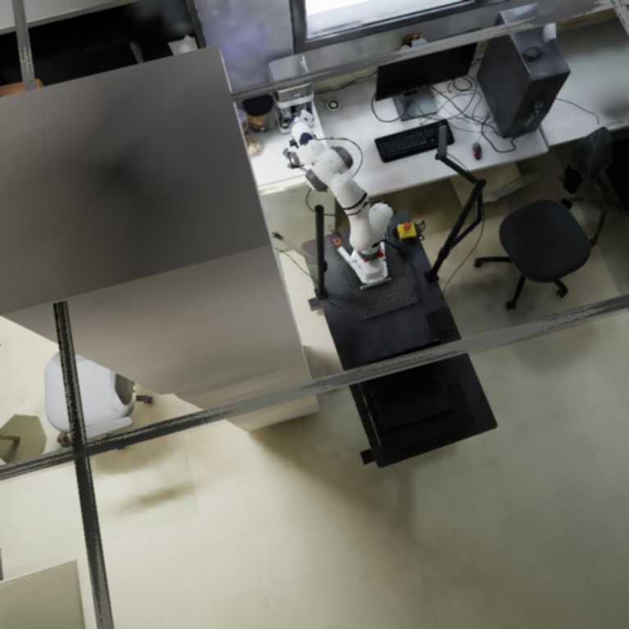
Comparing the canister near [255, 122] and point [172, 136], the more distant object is the canister near [255, 122].
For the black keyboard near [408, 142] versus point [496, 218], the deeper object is point [496, 218].
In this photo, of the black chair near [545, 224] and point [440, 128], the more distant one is the black chair near [545, 224].
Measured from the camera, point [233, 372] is 6.1 ft away.
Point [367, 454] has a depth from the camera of 10.9 ft.
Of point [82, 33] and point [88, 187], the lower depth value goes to point [88, 187].
